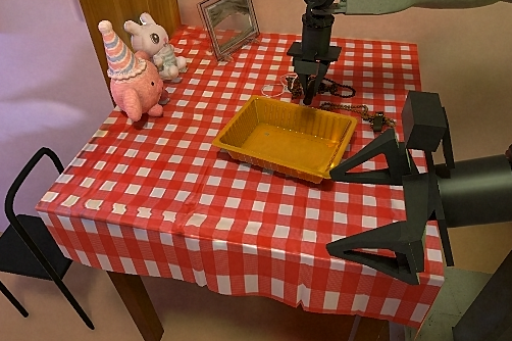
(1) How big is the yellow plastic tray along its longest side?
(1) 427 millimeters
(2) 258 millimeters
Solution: (2)
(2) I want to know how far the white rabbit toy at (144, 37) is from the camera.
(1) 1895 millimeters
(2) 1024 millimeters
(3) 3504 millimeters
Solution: (2)
